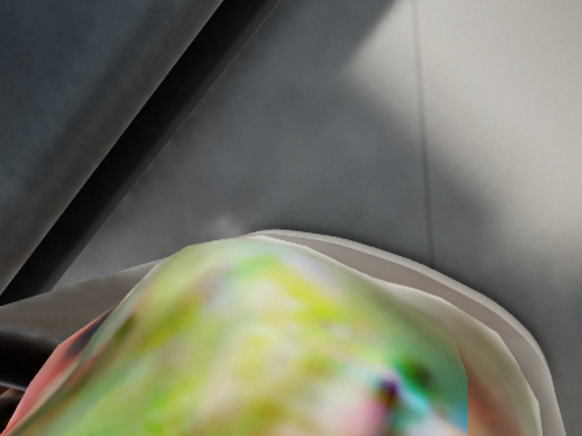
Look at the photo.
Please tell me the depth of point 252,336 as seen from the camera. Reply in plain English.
8 cm from the camera.

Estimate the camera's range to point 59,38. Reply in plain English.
That's 49 cm.

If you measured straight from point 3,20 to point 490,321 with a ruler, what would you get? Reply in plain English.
I get 38 cm.

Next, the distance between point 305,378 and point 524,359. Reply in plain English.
About 51 cm apart.

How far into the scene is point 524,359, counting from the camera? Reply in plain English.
55 cm, roughly.

